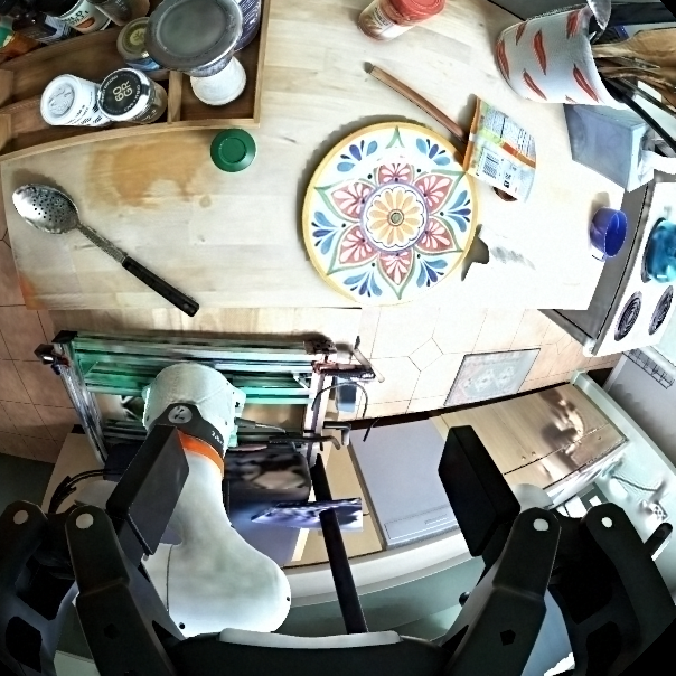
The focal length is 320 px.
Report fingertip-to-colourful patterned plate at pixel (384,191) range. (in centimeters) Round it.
Roughly 37 centimetres.
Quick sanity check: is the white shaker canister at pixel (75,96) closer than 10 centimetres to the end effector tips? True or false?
False.
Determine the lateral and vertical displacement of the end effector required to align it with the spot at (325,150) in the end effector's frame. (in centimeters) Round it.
Right 1 centimetre, then up 15 centimetres.
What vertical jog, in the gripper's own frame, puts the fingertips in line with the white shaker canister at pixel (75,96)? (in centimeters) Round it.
Up 20 centimetres.
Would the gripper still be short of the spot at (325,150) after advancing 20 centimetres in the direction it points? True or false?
True.
